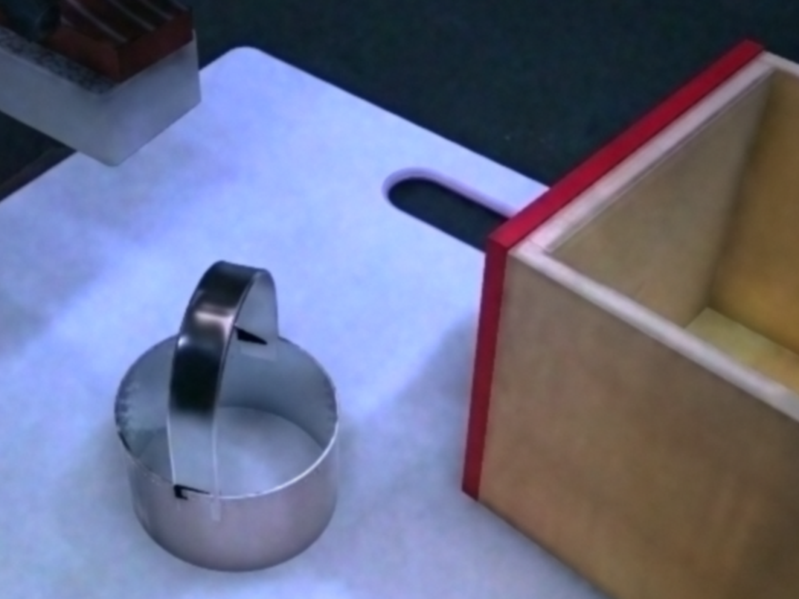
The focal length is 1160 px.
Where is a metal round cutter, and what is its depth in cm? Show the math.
Location: (154, 392)
Opposite edges: (120, 439), (338, 395)
Apparent span = sqrt((338 - 120)**2 + (439 - 395)**2) = 222 px
Real span ~ 5.9 cm
Depth = focal length * real span / apparent span = 1160 * 5.9 / 222 = 30.8 cm
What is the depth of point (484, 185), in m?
0.409
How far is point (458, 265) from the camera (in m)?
0.381
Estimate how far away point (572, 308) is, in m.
0.247
